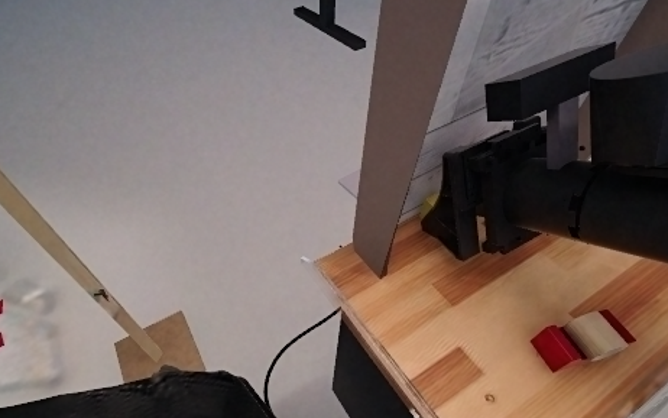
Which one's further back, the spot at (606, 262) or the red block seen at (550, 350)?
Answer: spot at (606, 262)
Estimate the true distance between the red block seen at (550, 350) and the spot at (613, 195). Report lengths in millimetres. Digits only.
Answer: 142
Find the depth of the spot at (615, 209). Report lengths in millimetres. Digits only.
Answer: 239
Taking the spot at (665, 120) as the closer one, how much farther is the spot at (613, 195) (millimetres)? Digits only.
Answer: 40
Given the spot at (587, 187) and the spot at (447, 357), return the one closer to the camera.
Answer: spot at (587, 187)
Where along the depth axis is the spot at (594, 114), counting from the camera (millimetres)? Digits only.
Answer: 227
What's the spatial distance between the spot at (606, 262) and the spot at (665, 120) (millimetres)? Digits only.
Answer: 246
